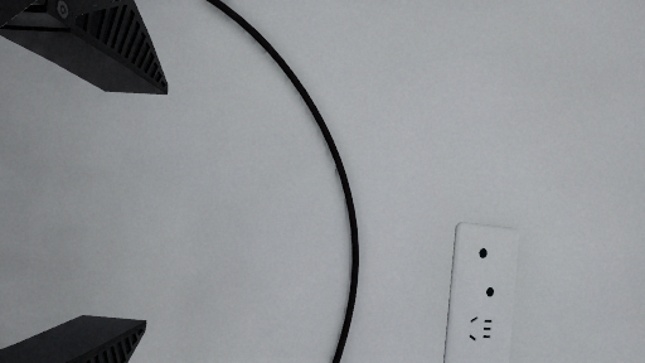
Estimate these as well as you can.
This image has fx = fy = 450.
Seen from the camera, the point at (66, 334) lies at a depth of 157 millimeters.
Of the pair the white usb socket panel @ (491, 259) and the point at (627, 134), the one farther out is the point at (627, 134).
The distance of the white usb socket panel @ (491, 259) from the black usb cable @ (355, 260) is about 125 millimeters.
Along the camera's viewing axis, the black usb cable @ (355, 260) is 331 millimeters out.
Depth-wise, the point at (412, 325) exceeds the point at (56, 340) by 202 millimeters.
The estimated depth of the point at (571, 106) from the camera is 413 millimeters.
